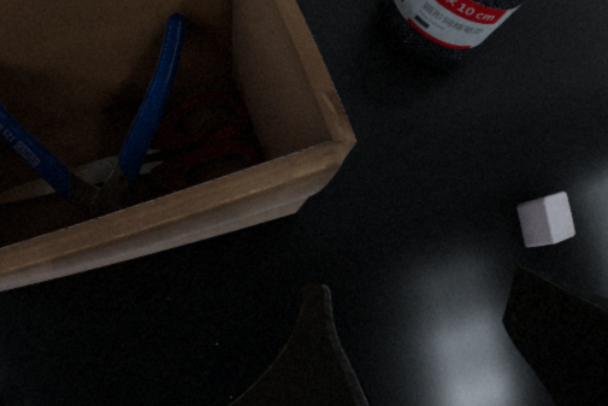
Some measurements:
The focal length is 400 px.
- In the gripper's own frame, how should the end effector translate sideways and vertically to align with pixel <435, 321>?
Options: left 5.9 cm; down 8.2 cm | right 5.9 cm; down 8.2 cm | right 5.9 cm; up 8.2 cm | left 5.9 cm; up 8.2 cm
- right 5.9 cm; down 8.2 cm
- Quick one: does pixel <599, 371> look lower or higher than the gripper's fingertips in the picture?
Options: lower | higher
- lower
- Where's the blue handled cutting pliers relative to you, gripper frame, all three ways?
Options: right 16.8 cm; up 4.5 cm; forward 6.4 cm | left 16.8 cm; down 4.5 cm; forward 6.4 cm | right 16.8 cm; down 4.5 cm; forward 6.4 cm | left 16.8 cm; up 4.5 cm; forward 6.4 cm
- left 16.8 cm; up 4.5 cm; forward 6.4 cm
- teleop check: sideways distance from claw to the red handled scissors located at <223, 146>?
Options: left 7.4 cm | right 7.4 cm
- left 7.4 cm
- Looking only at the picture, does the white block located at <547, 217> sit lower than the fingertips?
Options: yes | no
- no
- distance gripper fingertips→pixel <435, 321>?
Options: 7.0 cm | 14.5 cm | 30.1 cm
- 14.5 cm
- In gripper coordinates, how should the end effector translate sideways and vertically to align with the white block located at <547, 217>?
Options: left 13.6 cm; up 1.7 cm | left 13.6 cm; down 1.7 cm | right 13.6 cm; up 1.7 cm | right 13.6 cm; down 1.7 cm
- right 13.6 cm; down 1.7 cm
